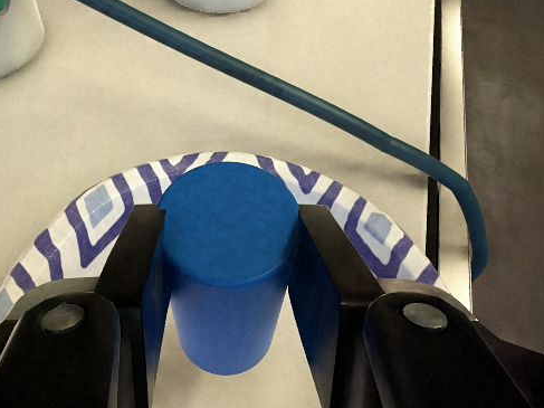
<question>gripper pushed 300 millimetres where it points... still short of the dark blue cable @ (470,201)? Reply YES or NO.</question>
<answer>NO</answer>
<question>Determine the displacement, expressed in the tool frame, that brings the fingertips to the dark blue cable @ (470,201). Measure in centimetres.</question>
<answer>12.2 to the right, 3.3 down and 11.3 forward</answer>
